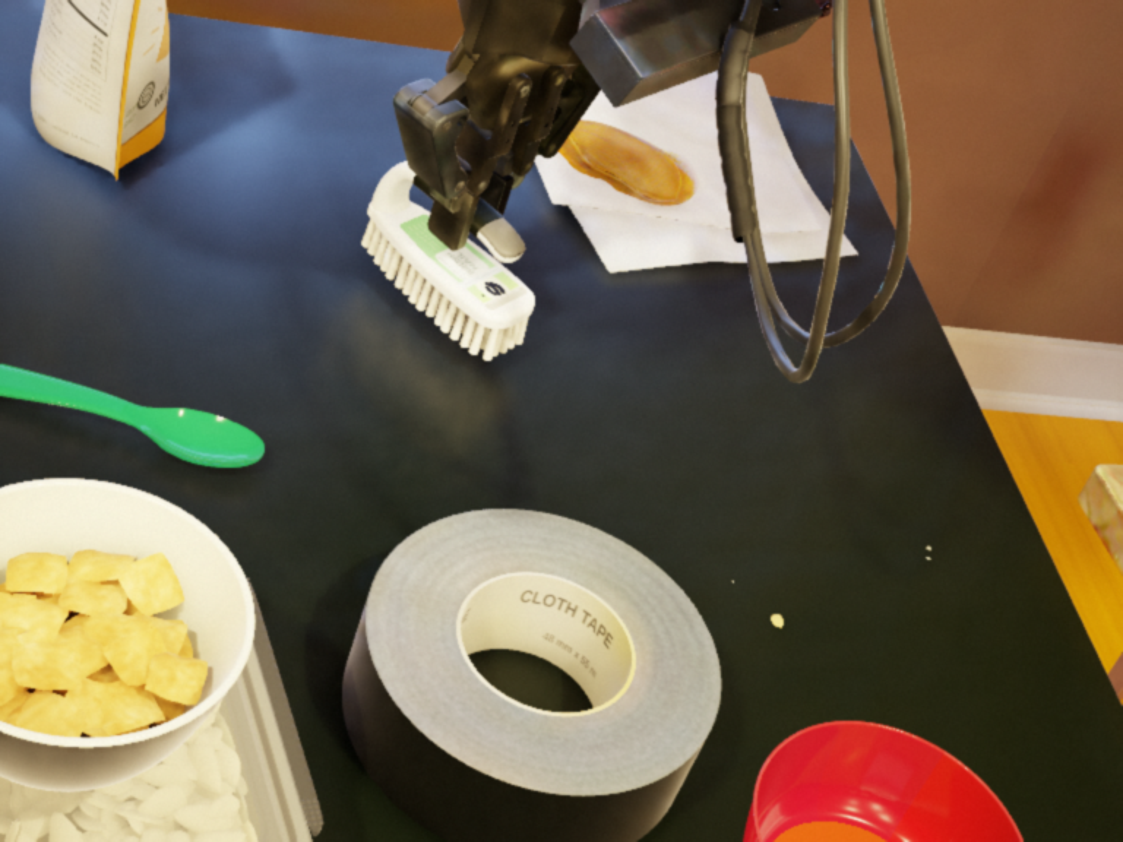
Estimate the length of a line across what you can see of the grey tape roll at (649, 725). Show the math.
True size ≈ 15.9 cm
Edge pixels: (343, 675), (720, 675)
Apparent size = 720 - 343 = 377 px
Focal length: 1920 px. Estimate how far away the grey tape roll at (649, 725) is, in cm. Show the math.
Distance = focal length * true size / apparent size = 1920 * 15.9 / 377 = 81.0 cm
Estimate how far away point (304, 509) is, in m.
0.888
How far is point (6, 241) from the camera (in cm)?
96.7
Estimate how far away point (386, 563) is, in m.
0.808
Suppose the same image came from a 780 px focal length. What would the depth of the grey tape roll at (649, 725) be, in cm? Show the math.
Distance = focal length * true size / apparent size = 780 * 15.9 / 377 = 32.9 cm
